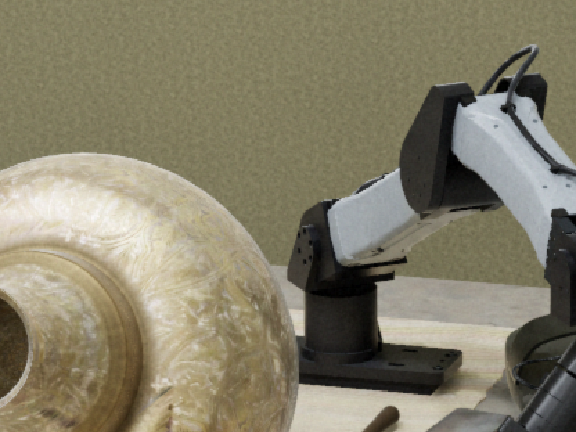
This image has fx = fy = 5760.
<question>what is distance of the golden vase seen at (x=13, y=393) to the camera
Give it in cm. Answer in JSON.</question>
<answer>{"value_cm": 411}</answer>
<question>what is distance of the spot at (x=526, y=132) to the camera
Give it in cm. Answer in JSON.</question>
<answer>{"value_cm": 447}</answer>
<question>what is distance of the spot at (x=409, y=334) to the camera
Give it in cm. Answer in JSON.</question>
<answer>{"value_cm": 501}</answer>
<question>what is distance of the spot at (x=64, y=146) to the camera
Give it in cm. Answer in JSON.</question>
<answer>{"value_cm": 525}</answer>
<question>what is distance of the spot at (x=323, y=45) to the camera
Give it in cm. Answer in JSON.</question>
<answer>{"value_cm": 515}</answer>
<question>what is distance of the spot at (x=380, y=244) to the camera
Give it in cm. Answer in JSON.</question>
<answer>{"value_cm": 474}</answer>
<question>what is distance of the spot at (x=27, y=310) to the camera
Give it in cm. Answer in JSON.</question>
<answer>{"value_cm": 415}</answer>
